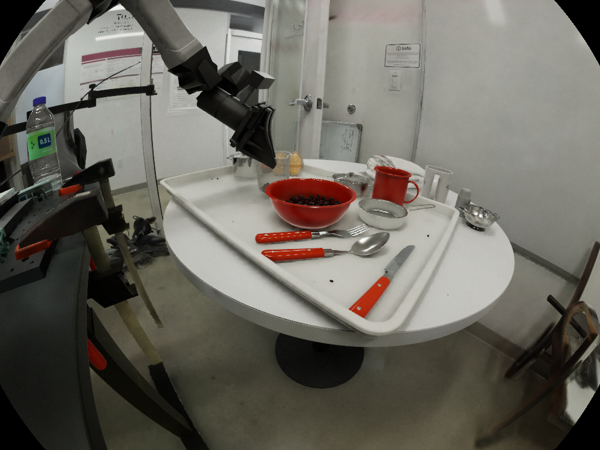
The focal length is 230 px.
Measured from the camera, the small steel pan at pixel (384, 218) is 0.399 m away.
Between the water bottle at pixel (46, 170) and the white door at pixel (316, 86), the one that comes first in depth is the water bottle.
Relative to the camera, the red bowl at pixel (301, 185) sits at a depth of 0.480 m.
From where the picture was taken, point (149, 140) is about 1.339 m away.
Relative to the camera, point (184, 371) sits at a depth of 0.758 m.
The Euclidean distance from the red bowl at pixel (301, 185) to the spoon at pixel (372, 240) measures 0.200 m.
